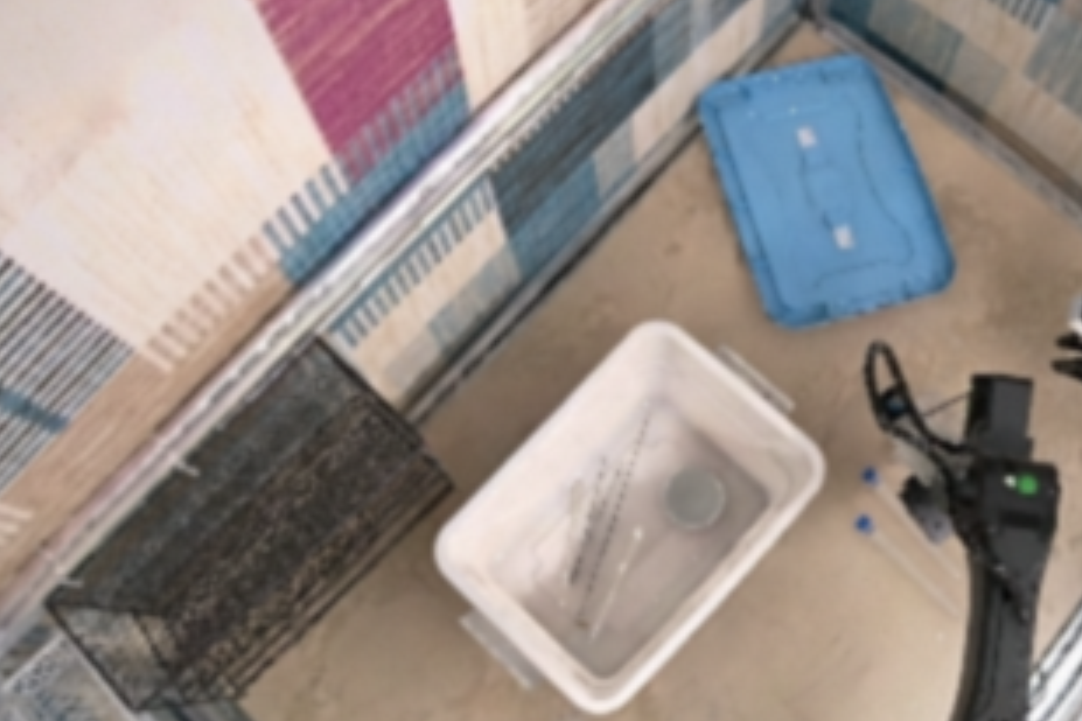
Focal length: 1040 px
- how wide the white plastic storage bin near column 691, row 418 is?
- 23.3 centimetres
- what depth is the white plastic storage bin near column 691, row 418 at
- 110.5 centimetres
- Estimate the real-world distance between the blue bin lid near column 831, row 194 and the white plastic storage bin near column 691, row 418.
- 32.8 centimetres
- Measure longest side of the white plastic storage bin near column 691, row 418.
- 37.7 centimetres
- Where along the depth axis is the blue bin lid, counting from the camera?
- 116.0 centimetres
